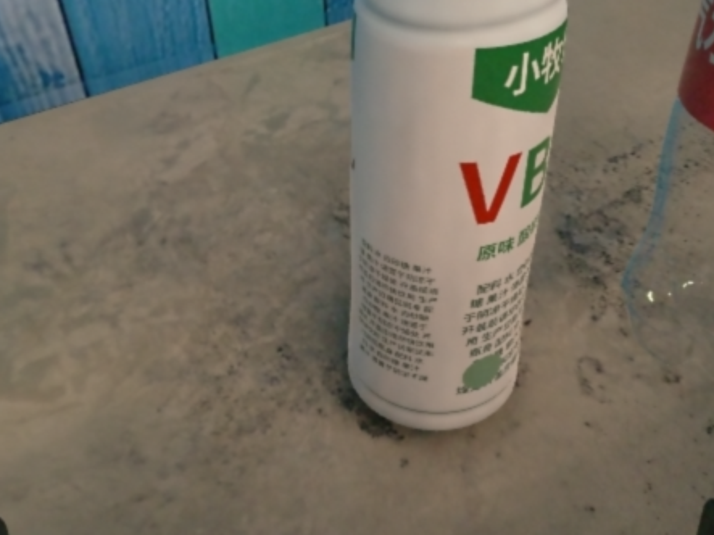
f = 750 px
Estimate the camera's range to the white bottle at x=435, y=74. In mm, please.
About 181 mm
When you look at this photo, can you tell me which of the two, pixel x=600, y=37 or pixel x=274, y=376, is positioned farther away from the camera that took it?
Pixel x=600, y=37
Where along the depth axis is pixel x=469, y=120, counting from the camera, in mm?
About 187 mm
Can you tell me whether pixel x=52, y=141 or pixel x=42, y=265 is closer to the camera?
Pixel x=42, y=265
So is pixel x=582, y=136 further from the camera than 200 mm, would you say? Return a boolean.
True
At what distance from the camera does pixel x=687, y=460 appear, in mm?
About 260 mm
